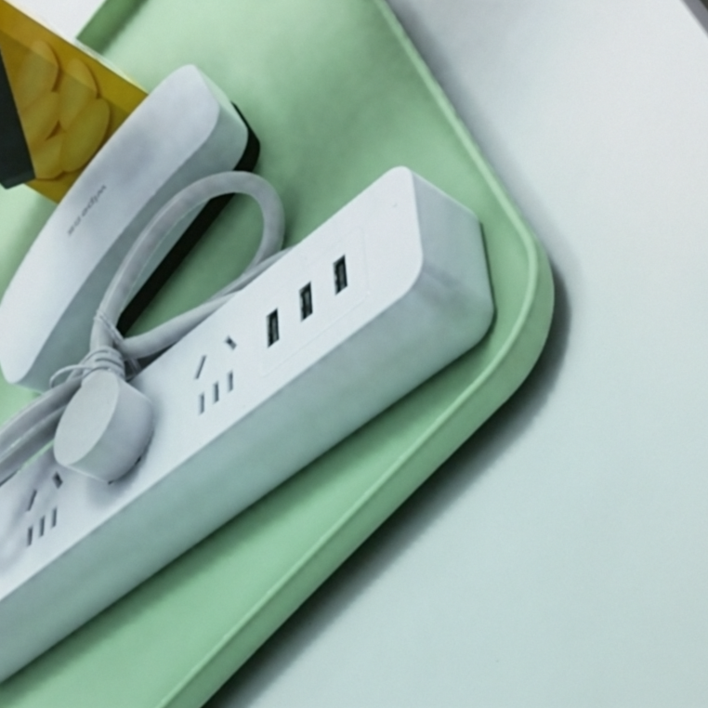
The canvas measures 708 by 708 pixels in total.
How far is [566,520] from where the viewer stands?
15.86 inches

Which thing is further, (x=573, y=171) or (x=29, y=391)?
(x=29, y=391)

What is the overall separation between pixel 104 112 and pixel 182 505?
232mm

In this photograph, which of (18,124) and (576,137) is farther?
(18,124)

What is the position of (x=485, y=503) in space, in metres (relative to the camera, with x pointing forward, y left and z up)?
(0.428, -0.034, -0.038)

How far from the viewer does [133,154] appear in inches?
23.71

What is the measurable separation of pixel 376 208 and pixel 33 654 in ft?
0.65

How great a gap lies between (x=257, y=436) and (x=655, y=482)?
0.427 ft

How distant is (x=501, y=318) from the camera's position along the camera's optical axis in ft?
1.47

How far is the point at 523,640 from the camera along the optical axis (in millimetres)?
396

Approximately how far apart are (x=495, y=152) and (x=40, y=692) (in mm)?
226

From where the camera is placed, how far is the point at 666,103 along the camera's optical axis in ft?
1.46

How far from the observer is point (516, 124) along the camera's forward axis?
49.3cm

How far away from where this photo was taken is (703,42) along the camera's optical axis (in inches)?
17.52

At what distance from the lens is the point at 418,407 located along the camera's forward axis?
459mm

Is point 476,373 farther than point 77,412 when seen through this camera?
No

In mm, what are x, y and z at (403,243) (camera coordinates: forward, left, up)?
(445, -13, 29)
